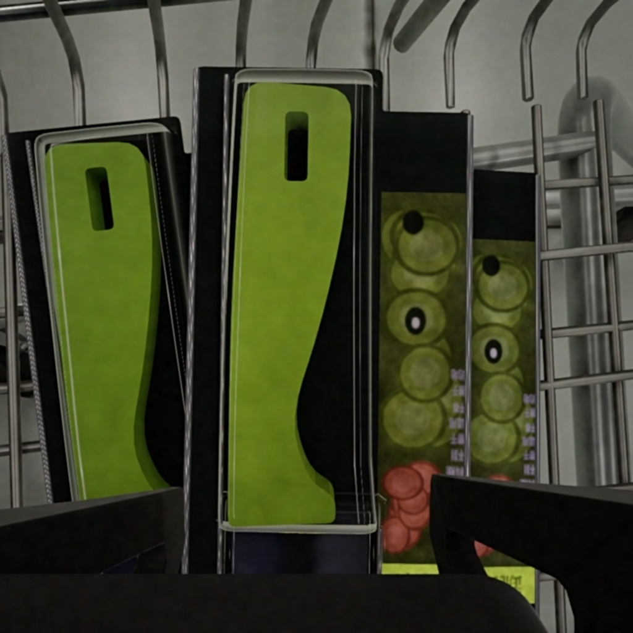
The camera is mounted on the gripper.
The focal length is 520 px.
To be in line with the spot at pixel (439, 382), the fingertips should slide 36 millimetres to the right.
Measured against the claw, the spot at pixel (561, 114) lies right.
Lining my fingers up with the spot at pixel (601, 169) takes a sideways move of 101 millimetres to the right.
In the camera picture, the jaws need to travel toward the spot at pixel (561, 114) by going up.
The TCP, moving up or down in the tool frame to center on the spot at pixel (601, 169), needs to go 88 millimetres up.
The along-axis distance from the fingertips to the spot at pixel (601, 169) works out to 72 millimetres.
